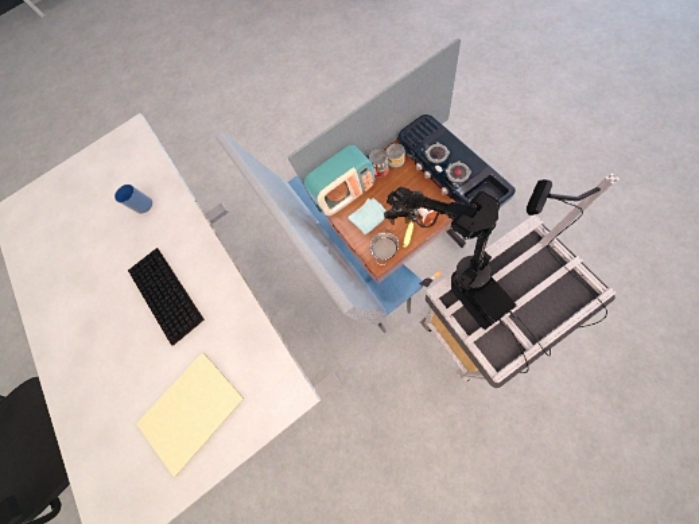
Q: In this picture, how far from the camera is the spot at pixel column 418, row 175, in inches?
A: 45.8 inches.
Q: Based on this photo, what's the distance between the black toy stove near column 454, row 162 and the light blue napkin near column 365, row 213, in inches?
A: 14.5 inches.
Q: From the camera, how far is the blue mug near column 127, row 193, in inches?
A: 50.1 inches.
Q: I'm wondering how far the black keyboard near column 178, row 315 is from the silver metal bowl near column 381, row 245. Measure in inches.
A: 28.9 inches.
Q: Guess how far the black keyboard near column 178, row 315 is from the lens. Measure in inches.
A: 43.7 inches.
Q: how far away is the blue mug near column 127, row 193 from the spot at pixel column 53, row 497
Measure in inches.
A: 47.1 inches.
